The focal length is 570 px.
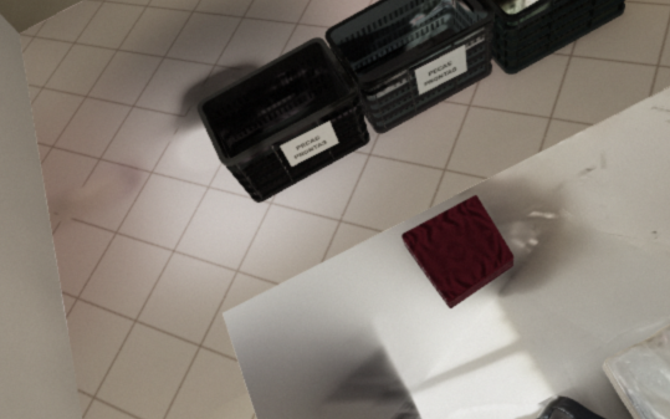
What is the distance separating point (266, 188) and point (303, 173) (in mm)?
158

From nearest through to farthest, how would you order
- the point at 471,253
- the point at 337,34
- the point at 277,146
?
1. the point at 471,253
2. the point at 277,146
3. the point at 337,34

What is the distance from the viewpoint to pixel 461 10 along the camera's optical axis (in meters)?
2.294

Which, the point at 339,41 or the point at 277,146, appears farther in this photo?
the point at 339,41

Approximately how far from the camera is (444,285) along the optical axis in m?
1.049

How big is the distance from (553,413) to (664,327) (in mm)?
233

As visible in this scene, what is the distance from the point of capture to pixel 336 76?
225.6cm

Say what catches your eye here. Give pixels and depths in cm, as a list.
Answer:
- dark red folded garment (453, 267): 105.8 cm

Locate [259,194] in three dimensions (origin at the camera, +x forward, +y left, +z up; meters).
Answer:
(2.252, 0.296, 0.057)

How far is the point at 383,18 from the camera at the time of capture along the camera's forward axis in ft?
7.537

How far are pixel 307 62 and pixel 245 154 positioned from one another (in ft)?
1.651

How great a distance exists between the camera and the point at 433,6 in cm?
236.0

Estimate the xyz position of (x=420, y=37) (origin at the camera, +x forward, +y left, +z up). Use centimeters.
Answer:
(245.5, -36.1, 71.9)

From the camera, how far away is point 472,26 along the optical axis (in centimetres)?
206.2

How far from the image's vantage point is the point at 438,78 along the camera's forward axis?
2.172 meters

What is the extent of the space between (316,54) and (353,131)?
1.118ft

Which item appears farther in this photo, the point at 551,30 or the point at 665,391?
the point at 551,30

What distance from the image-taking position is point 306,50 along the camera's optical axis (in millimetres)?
2249
